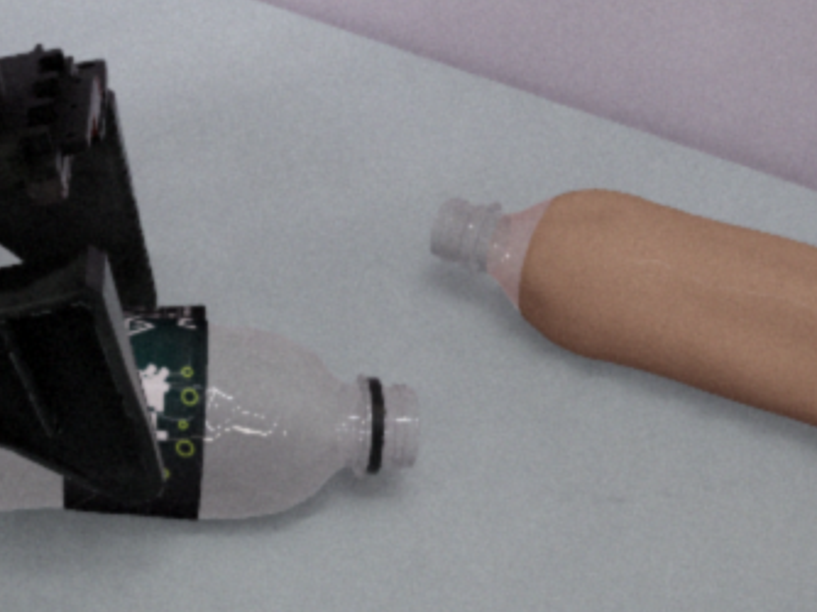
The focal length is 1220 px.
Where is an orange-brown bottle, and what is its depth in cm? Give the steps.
Location: (610, 294)
Edge pixels: (721, 396), (763, 232)
Apparent span = sqrt((763 - 721)^2 + (396 - 232)^2) = 169 px
Real span ≈ 6.3 cm
Depth = focal length * real span / apparent span = 1220 * 6.3 / 169 = 45.5 cm
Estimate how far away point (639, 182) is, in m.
0.635
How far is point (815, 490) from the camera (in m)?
0.418
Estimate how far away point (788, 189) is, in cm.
64.1
